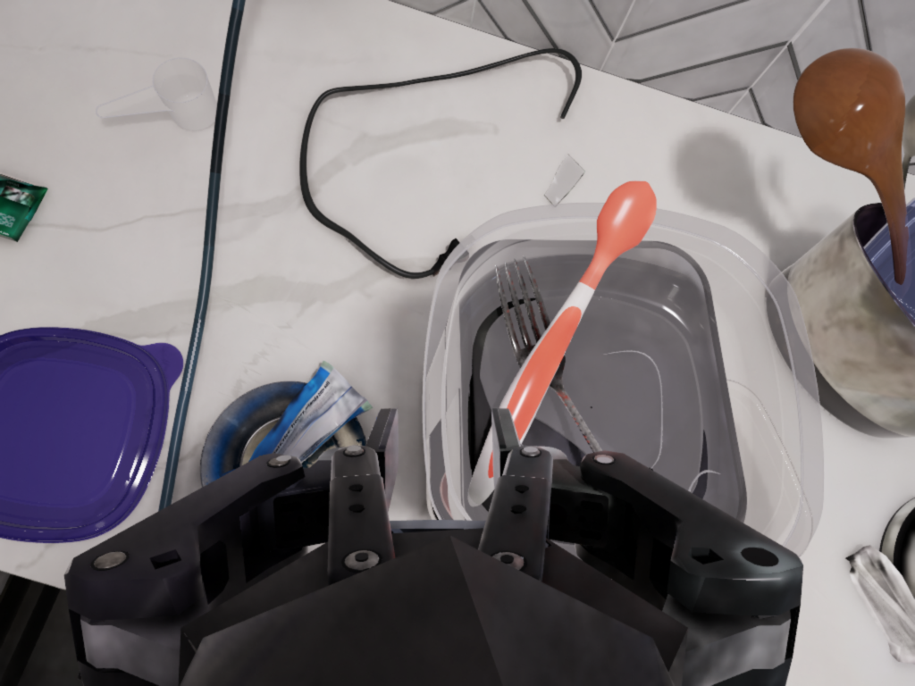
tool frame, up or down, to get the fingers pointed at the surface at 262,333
down

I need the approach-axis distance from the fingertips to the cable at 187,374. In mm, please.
276 millimetres

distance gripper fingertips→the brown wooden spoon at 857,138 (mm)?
388 millimetres

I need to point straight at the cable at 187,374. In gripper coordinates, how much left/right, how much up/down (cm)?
21 centimetres left; 6 centimetres down

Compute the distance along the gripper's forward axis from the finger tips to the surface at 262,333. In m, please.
0.35 metres

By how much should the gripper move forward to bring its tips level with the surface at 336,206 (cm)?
42 centimetres

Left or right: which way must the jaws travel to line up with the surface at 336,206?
left

